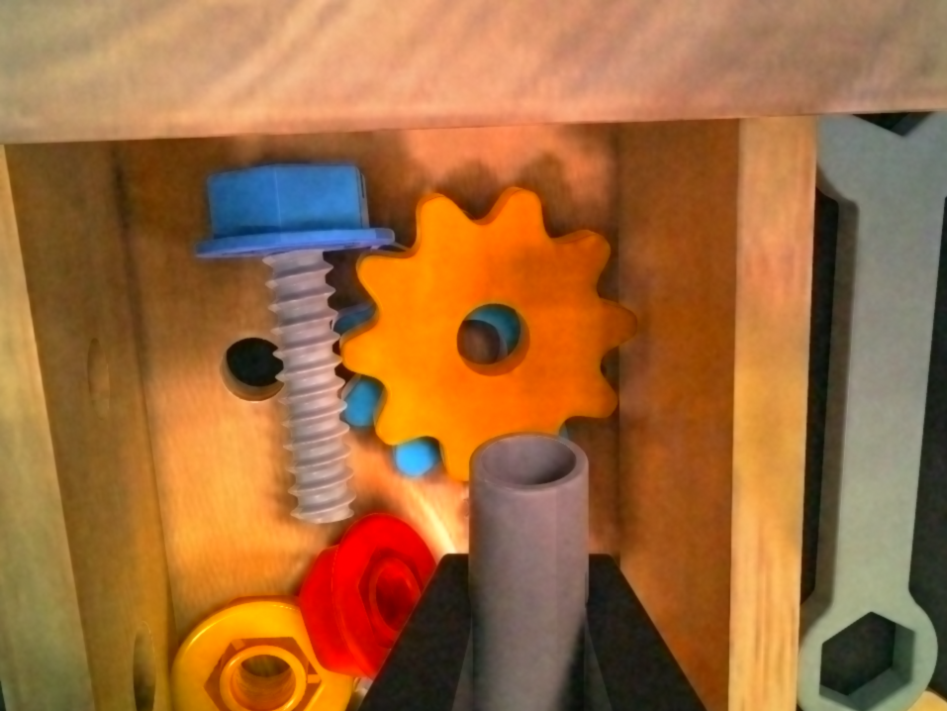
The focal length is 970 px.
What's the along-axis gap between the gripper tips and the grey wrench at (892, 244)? Roughly 0.094 m
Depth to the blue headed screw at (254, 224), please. Roughly 0.154 m
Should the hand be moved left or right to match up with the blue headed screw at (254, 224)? Left
